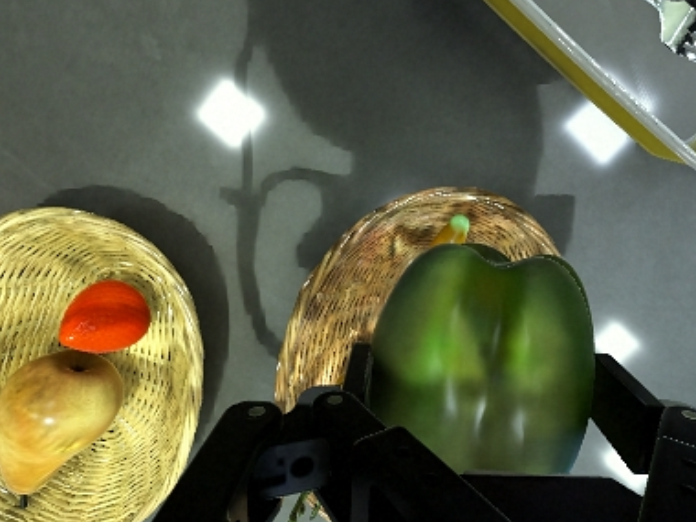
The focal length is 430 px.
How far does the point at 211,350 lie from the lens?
32.4 centimetres

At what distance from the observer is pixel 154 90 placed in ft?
0.935

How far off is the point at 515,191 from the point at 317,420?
0.715 ft

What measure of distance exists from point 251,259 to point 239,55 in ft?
0.420

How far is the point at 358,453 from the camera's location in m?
0.089

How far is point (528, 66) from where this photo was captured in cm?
25.1

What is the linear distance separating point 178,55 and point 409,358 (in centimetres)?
24.7

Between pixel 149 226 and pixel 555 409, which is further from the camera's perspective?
pixel 149 226

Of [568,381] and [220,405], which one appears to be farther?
[220,405]

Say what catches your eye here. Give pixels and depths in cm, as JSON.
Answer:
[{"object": "red toy food", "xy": [96, 306], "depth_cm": 27.6}, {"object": "pear", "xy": [57, 383], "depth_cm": 27.7}, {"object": "metal fork", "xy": [676, 32], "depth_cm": 23.0}]

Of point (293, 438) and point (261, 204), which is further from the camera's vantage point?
point (261, 204)

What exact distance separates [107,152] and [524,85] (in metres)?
0.269

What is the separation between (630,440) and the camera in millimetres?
115

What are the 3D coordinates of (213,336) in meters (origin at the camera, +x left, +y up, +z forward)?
(0.093, -0.054, 0.321)

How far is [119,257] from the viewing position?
1.009 ft

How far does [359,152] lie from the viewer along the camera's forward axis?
277 millimetres

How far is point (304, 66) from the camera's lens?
0.269 m

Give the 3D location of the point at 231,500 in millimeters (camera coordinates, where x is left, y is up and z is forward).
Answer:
(20, -43, 81)
